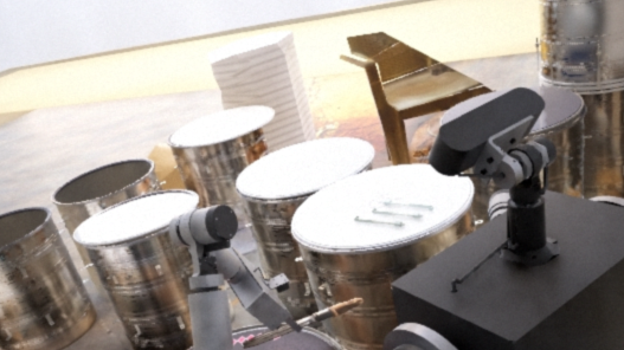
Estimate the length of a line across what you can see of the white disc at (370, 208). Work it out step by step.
Real size: about 46.9 cm
Opposite edges: (292, 224), (473, 188)
Size in pixels = sqrt((473 - 292)^2 + (224 - 188)^2) = 185 px
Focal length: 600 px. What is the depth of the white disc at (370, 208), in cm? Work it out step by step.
Distance = focal length * real size / size in pixels = 600 * 46.9 / 185 = 152.1 cm
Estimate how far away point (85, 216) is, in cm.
230.8
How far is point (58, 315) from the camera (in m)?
2.216
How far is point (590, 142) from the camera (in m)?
2.148
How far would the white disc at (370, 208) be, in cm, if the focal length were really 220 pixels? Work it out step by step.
Distance = focal length * real size / size in pixels = 220 * 46.9 / 185 = 55.8 cm
